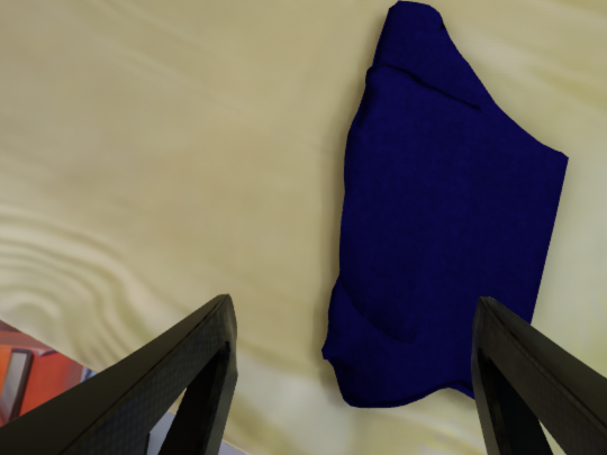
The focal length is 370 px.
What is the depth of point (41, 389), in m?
0.51
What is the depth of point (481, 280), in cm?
14.3
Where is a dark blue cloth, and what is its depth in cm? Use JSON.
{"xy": [472, 221], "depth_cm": 14.8}
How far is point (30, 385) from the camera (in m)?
0.50
